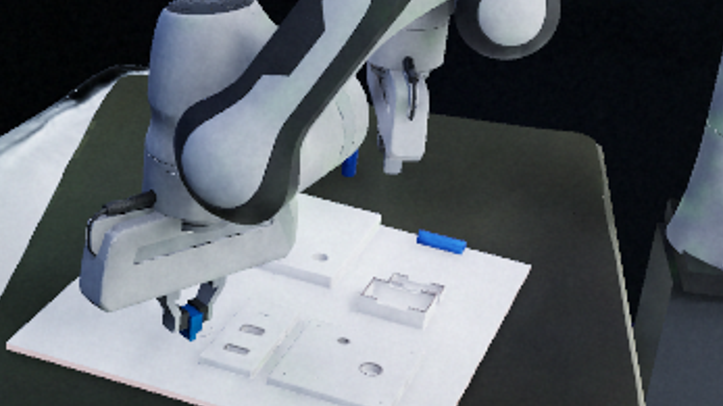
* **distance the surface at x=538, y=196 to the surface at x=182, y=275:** 0.6 m
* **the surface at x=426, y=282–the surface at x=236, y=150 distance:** 0.5 m
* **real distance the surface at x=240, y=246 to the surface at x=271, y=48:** 0.3 m
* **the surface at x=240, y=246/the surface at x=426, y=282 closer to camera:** the surface at x=240, y=246
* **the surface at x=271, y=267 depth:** 1.6 m
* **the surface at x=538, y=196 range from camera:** 1.8 m
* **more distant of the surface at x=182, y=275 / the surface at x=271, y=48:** the surface at x=182, y=275
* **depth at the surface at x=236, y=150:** 1.1 m
